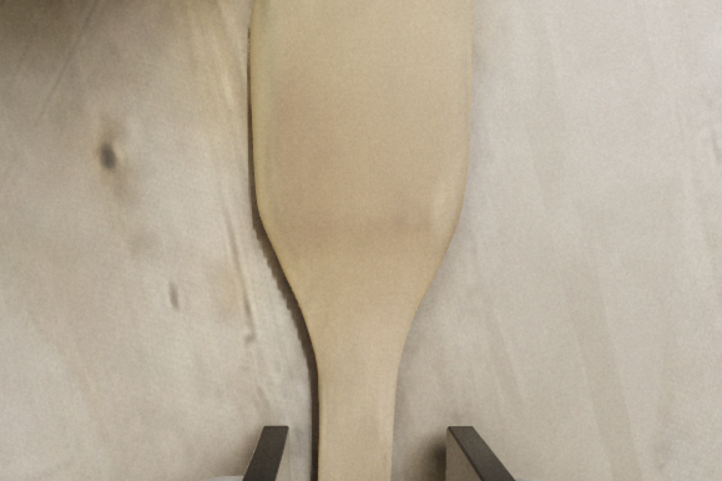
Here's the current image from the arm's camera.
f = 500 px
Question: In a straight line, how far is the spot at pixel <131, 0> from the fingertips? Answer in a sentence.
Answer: Distance is 148 mm.

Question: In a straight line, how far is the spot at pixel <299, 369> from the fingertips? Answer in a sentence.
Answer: Distance is 31 mm.

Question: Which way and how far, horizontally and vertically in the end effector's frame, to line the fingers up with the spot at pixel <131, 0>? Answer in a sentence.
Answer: The gripper should go 68 mm left and 131 mm up.

